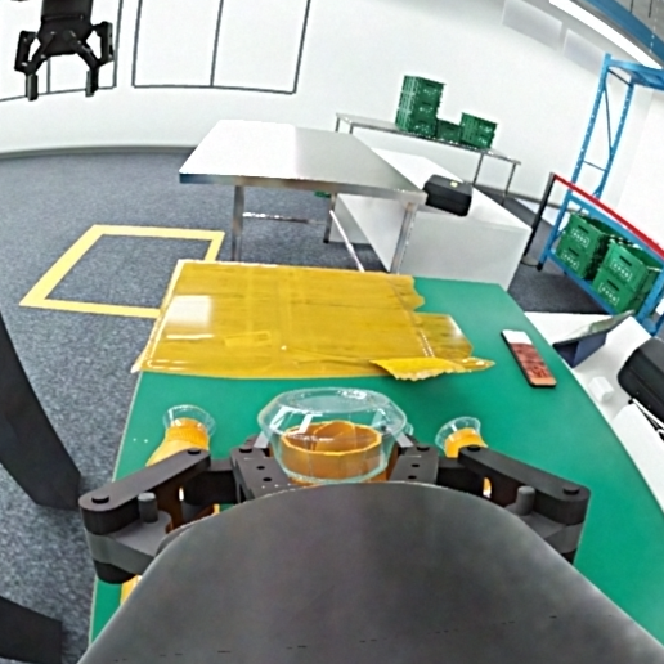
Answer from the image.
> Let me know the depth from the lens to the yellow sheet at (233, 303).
65.4 cm
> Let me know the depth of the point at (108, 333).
146.9 cm
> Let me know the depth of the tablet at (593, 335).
63.0 cm
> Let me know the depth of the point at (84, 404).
116.0 cm
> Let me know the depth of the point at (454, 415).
53.8 cm
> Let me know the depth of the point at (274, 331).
61.4 cm
